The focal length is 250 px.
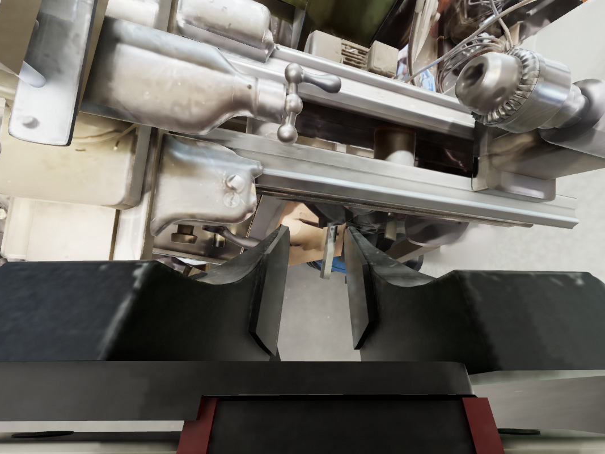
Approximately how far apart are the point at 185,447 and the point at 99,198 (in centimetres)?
20.7

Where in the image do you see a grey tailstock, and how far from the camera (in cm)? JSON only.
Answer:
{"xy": [583, 122], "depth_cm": 18.0}

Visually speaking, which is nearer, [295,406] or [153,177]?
[295,406]

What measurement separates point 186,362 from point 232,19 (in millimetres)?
299

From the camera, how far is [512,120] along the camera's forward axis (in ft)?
0.572

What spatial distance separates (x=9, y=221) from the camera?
0.640 ft

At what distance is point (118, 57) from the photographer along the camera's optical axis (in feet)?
0.520

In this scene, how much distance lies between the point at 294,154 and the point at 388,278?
0.215 m

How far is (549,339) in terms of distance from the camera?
0.084 ft

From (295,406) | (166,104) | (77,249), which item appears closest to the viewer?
(295,406)

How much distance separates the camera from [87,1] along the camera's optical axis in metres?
0.134

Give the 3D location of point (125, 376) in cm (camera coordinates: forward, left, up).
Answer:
(2.7, 1.8, -1.5)

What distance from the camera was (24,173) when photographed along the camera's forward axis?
177 mm

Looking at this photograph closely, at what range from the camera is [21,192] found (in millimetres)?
176

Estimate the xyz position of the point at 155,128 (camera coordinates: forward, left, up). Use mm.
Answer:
(216, 119, 81)

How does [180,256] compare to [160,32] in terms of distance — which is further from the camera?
[180,256]

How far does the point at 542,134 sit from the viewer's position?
209 millimetres

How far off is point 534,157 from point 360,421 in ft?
1.121
